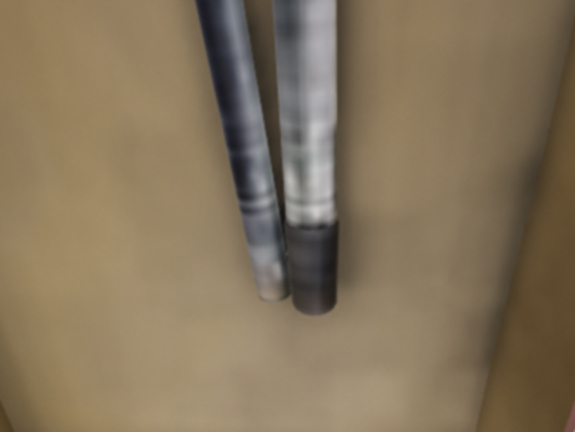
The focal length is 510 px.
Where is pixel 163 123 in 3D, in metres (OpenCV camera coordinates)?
(-0.040, -0.029, 0.177)

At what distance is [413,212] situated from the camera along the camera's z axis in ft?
0.608

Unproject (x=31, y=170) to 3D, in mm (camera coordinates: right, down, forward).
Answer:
(-87, -14, 186)

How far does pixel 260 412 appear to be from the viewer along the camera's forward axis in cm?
23.0

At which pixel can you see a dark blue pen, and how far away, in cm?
(220, 42), 15.3 cm

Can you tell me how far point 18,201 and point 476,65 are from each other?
161 millimetres

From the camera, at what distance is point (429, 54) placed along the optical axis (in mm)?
164

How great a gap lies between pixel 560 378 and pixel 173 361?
15.2 centimetres

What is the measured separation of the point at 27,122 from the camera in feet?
0.587

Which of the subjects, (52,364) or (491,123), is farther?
(52,364)

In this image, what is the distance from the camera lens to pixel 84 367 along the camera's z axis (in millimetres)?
223

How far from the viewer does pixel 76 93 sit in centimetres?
17.4

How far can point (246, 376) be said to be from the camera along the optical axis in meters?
0.221

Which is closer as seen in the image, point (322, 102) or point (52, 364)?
point (322, 102)

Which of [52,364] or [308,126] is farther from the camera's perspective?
[52,364]

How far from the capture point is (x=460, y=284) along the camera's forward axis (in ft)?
0.646

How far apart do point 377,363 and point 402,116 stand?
4.14 inches

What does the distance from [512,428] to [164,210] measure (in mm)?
152
